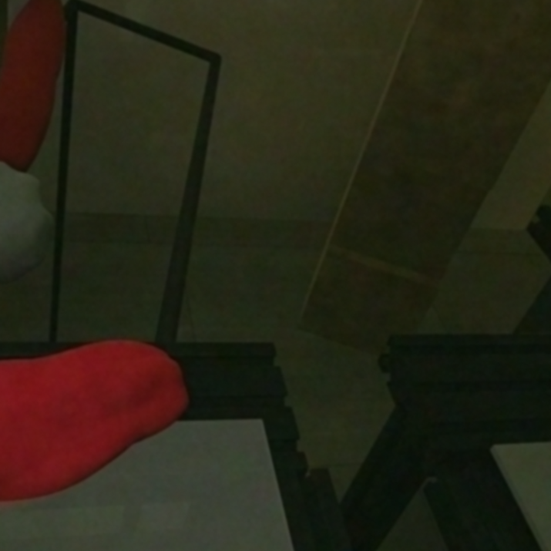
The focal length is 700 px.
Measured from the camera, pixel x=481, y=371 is 0.477 m away.
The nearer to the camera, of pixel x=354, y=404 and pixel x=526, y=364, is pixel x=526, y=364.
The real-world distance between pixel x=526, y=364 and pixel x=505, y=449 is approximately 0.085 m.
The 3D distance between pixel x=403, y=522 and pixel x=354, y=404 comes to 0.248 m.
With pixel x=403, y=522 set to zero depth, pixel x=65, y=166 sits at -0.220 m.
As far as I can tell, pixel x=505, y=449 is 0.429 m from the camera.
